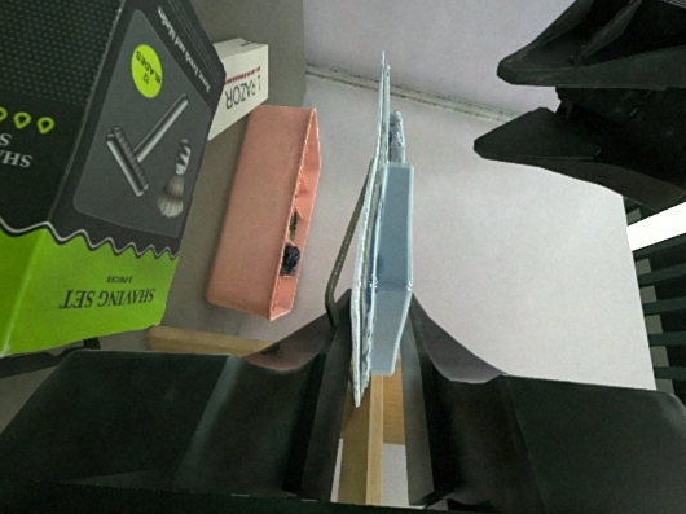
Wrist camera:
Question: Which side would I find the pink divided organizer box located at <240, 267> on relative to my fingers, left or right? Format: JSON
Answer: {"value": "left"}

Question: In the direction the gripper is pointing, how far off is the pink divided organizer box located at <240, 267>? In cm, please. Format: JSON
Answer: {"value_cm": 15.4}

